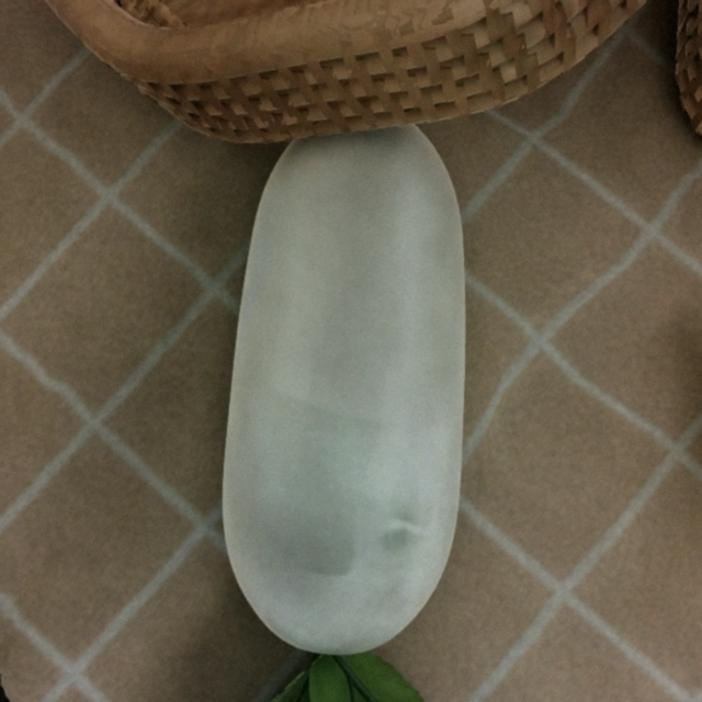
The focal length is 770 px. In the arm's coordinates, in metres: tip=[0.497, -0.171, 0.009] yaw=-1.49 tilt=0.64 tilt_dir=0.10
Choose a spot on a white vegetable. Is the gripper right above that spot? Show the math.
White vegetable: pixel (371, 227)
Where the gripper would land: (376, 581)
Error right in the image ≈ 0.000 m
Error up in the image ≈ 0.070 m
Image right, in the arm's axes = (cos(yaw), sin(yaw)) = (cos(-1.49), sin(-1.49)) = (0.081, -0.997)
Image up, in the arm's axes = (-sin(yaw), cos(yaw)) = (0.997, 0.081)
Move = error right × image right + error up × image up = 0.000 × (0.081, -0.997) + 0.070 × (0.997, 0.081) = (0.070, 0.006) m
Target = tip + move = (0.497, -0.171) + (0.070, 0.006) = (0.567, -0.165) m
Distance to move = √(0.070² + 0.006²) = 0.070 m
Lined up (within 0.02 m)? 0.070 ≥ 0.02, so no
